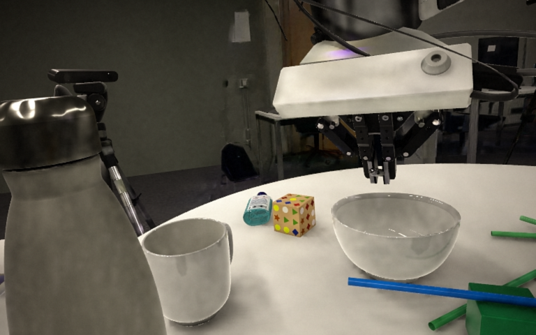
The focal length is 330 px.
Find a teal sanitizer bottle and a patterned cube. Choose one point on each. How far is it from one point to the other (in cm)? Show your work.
Teal sanitizer bottle: pixel (259, 214), depth ≈ 60.2 cm
Patterned cube: pixel (287, 212), depth ≈ 55.2 cm
Difference in the image plane ≈ 4.9 cm
Depth difference = 60.2 - 55.2 = 5.0 cm
Total distance = √(difference in the image plane² + depth difference²) = √(4.9² + 5.0²) = 7.0 cm
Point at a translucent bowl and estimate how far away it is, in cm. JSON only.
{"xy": [423, 239], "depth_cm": 35.3}
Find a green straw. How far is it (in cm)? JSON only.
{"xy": [447, 317], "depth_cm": 33.8}
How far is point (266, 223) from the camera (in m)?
0.62
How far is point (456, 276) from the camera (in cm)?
41.6
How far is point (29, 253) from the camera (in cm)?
14.1
